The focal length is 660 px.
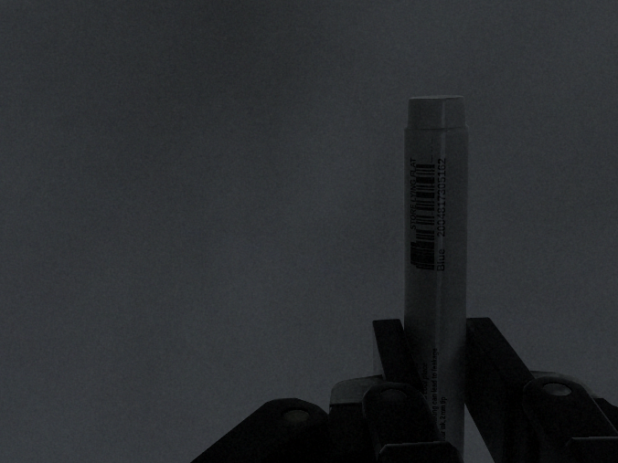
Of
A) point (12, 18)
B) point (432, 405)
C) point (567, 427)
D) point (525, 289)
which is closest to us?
point (567, 427)

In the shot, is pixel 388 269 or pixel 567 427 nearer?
pixel 567 427

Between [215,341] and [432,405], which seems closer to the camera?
[432,405]

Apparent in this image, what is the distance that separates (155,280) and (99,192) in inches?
1.86

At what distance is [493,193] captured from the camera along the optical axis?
291 millimetres

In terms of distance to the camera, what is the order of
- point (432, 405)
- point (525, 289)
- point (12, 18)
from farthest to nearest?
point (525, 289) → point (12, 18) → point (432, 405)

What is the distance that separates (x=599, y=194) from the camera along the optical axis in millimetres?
292

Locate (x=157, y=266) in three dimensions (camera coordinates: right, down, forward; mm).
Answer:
(-69, 16, 299)

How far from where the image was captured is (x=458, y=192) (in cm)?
14.8

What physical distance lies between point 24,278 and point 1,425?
0.078 meters

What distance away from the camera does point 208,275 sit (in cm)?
30.0

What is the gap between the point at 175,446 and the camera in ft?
1.058

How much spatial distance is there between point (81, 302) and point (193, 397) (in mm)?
70

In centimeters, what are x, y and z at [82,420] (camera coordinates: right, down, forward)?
(-11.0, 9.2, 31.9)

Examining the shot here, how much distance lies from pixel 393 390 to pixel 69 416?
0.242m

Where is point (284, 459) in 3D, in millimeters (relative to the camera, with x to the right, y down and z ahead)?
(-4, 38, 109)

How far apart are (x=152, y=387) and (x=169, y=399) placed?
0.010 m

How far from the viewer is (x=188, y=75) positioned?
27.7 centimetres

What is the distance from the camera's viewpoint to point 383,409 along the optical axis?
0.390ft

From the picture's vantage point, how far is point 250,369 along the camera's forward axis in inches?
12.29

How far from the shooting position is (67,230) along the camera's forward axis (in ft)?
0.964

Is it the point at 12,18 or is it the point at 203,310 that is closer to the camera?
the point at 12,18

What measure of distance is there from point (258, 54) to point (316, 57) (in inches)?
0.96
